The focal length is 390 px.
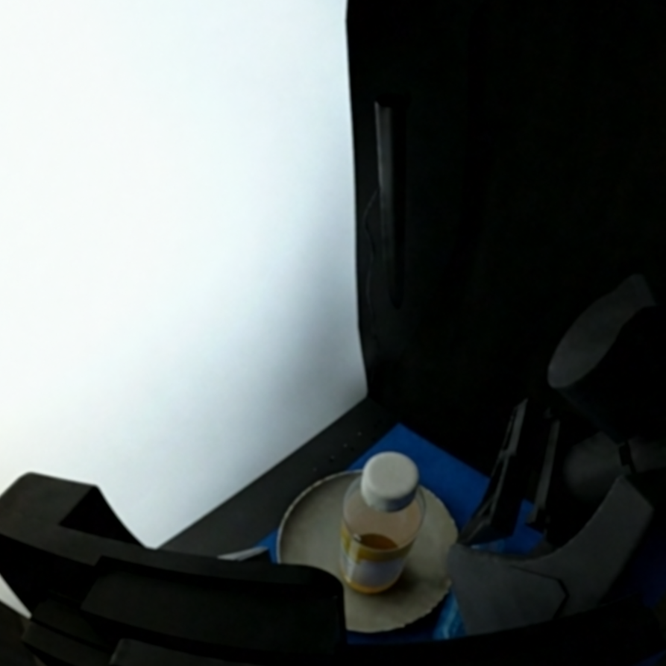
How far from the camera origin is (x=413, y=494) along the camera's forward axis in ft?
0.80

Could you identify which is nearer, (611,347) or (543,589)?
(543,589)

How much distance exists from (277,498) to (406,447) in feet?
0.62

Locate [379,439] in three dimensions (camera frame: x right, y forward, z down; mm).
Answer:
(66, 524, 149)

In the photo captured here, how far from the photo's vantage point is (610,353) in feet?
0.42

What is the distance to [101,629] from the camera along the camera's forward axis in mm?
29

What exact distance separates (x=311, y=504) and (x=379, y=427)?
0.16m

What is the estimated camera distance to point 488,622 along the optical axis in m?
0.09

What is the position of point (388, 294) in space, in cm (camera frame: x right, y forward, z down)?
(8.4, 57.4, -5.7)

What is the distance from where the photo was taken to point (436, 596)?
32.1 centimetres

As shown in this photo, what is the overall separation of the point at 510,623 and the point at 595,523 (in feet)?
0.16

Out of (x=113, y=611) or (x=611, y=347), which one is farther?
(x=611, y=347)

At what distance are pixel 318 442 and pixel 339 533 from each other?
144 millimetres

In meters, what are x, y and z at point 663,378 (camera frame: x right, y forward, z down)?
(0.143, 0.123, 0.019)

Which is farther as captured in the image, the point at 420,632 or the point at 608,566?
the point at 420,632

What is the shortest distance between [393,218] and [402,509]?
31.0 centimetres

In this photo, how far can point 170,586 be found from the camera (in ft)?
0.11

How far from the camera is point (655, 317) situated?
11.7 centimetres

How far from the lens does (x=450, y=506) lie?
0.43m

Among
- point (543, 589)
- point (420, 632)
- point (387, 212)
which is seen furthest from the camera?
point (387, 212)

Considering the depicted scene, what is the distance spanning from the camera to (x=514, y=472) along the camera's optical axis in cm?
22.4

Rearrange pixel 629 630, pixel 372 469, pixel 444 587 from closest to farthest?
1. pixel 629 630
2. pixel 372 469
3. pixel 444 587

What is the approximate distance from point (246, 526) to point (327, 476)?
0.407 feet
